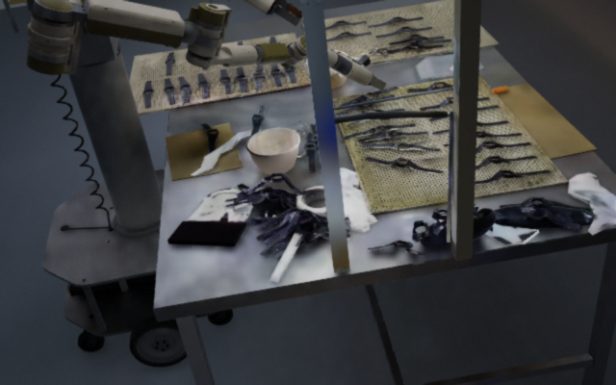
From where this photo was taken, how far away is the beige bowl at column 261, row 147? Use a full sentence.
The distance from the camera to the beige bowl at column 261, row 147 is 1.87 m.
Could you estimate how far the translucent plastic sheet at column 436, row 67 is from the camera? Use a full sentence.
Looking through the camera, the translucent plastic sheet at column 436, row 67 is about 2.24 m away.
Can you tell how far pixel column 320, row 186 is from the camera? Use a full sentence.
Measured from the camera, pixel column 320, row 186 is 1.69 m away.
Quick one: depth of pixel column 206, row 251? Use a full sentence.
The range from the camera to pixel column 206, row 251 is 1.57 m.
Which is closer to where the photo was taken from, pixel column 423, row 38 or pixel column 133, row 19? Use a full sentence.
Comparing pixel column 423, row 38 with pixel column 133, row 19, the nearer to the camera is pixel column 133, row 19.
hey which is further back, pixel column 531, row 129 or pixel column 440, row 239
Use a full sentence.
Of pixel column 531, row 129 and pixel column 440, row 239, the more remote from the camera is pixel column 531, row 129.
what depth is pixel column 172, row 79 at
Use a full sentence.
As far as I can tell, pixel column 172, row 79 is 2.38 m from the camera.
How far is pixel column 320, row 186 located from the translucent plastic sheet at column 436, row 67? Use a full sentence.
The actual distance between pixel column 320, row 186 and the translucent plastic sheet at column 436, row 67 is close to 0.78 m.
